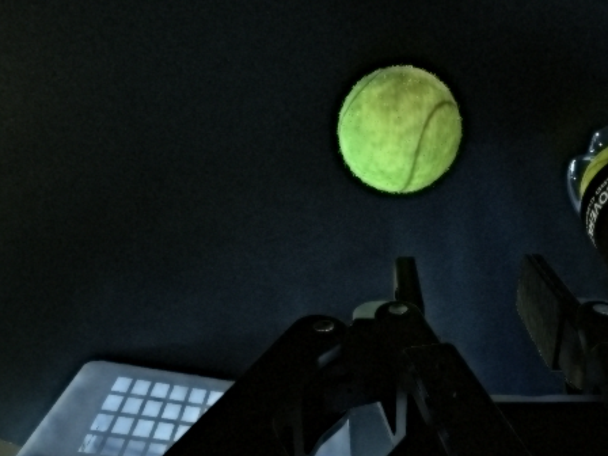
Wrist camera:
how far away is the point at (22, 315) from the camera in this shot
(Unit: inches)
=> around 17.9 in
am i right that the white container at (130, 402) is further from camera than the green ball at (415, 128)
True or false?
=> true
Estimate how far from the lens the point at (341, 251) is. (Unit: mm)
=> around 375 mm
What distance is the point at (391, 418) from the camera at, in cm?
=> around 11.8 cm
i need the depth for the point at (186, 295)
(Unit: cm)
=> around 41.9 cm
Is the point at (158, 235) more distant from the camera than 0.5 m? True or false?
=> false
